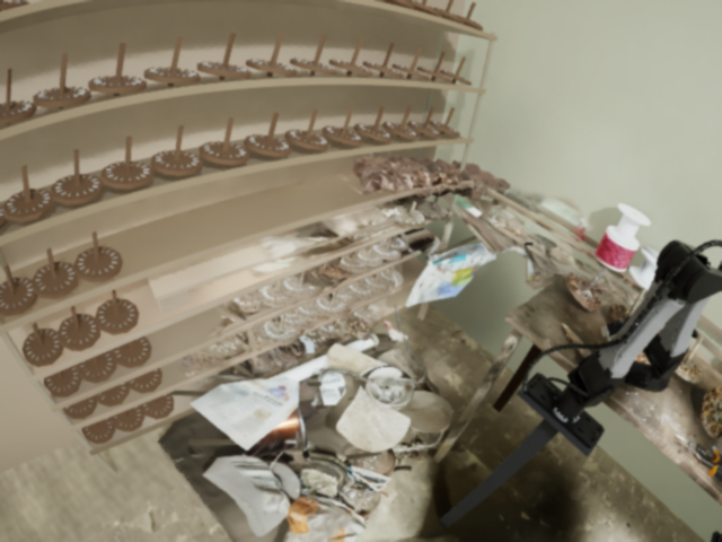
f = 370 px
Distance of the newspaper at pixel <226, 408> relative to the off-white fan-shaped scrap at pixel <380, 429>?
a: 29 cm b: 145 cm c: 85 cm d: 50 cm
d
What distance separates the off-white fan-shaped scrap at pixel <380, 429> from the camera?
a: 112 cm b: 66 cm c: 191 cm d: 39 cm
a
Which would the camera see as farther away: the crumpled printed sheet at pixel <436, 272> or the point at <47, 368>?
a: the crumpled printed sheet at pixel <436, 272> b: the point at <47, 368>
a
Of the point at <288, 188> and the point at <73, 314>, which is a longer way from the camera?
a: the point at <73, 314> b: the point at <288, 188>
b
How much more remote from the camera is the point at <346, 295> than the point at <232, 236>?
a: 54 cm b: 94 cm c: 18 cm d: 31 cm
a
